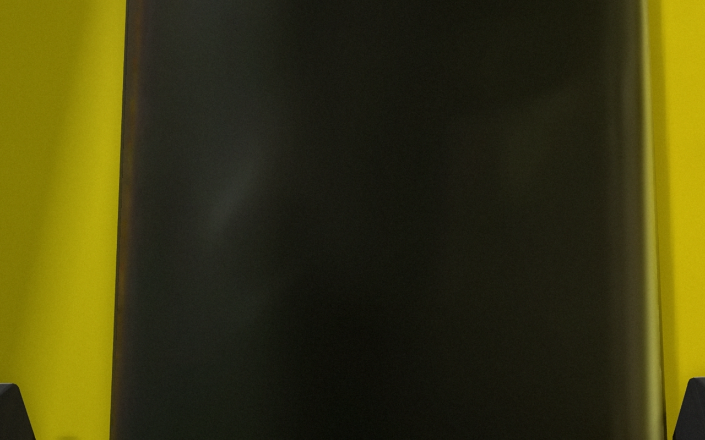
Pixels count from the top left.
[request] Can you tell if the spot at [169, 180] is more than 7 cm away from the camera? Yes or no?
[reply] yes
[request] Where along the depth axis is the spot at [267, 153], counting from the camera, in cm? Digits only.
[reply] 11.5
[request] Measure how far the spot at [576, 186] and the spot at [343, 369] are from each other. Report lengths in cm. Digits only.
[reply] 4.4
